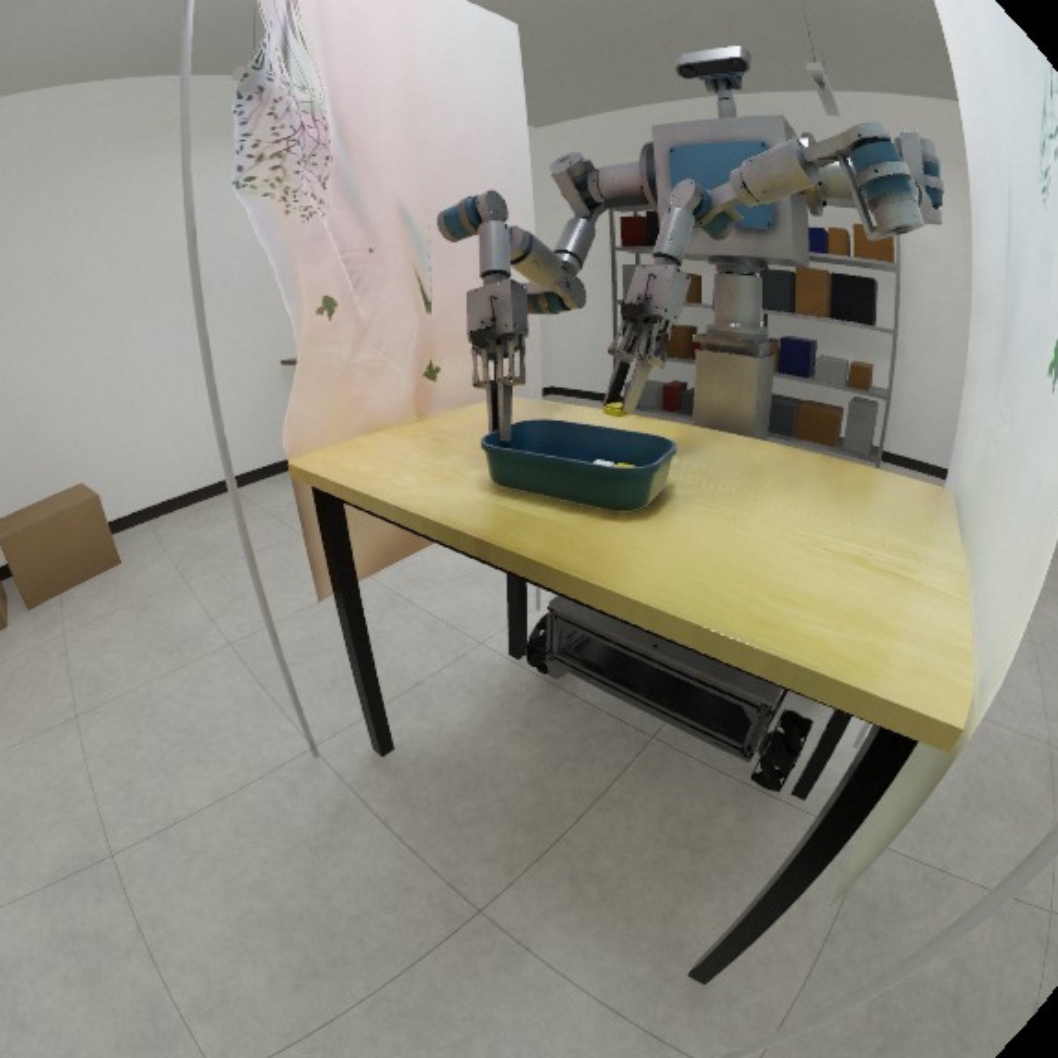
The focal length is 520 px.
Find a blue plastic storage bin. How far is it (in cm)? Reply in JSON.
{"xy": [546, 449], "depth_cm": 76.0}
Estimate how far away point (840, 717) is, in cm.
77.9
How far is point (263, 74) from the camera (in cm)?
50.4
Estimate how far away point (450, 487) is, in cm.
68.5
